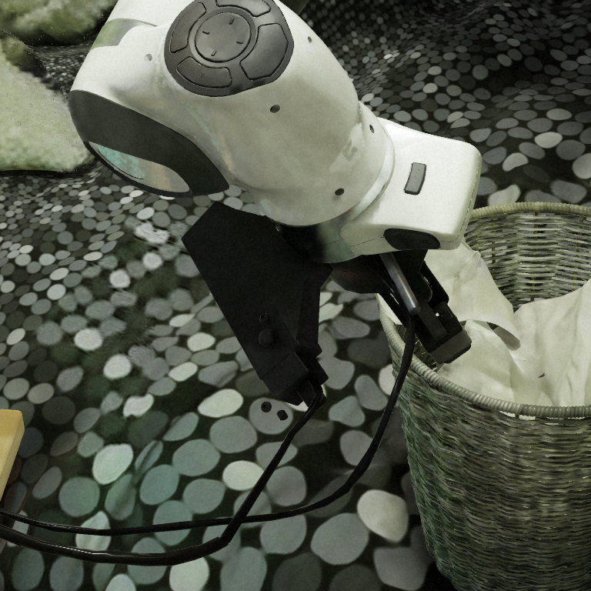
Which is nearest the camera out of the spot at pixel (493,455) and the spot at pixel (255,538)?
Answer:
The spot at pixel (493,455) is closer to the camera.
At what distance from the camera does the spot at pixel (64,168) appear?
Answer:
Looks like 2.13 m.
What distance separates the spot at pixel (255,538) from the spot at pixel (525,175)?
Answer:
roughly 0.60 m
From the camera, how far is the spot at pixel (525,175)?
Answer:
It's 2.06 m away.
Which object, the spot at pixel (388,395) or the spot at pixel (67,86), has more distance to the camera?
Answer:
The spot at pixel (67,86), it's more distant.
